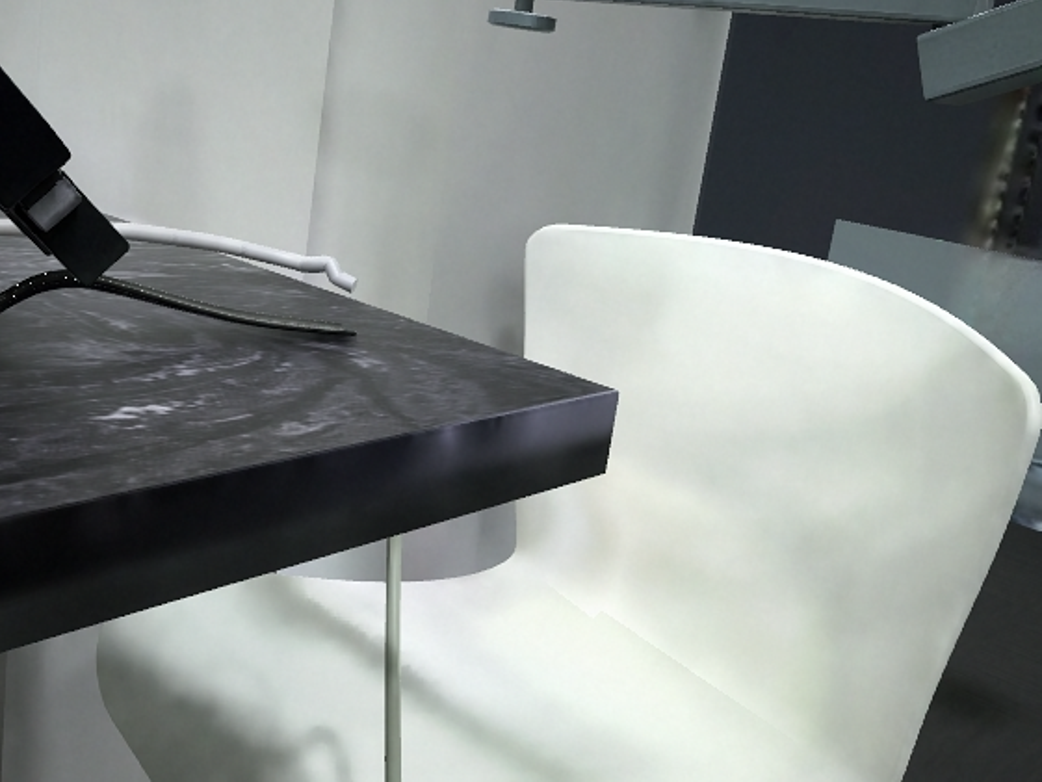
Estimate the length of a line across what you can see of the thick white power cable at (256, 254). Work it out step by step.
Actual size ≈ 11.9 cm
Endpoints: (121, 222), (358, 279)
Size in pixels = √((358 − 121)² + (279 − 222)²) = 244 px
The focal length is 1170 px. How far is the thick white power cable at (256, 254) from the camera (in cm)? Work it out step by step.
Distance = focal length × actual size ÷ size in pixels = 1170 × 11.9 ÷ 244 = 57.1 cm
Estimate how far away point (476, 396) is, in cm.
45.0
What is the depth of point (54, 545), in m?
0.305
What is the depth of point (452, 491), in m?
0.422
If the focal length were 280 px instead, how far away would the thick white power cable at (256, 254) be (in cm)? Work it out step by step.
Distance = focal length × actual size ÷ size in pixels = 280 × 11.9 ÷ 244 = 13.7 cm
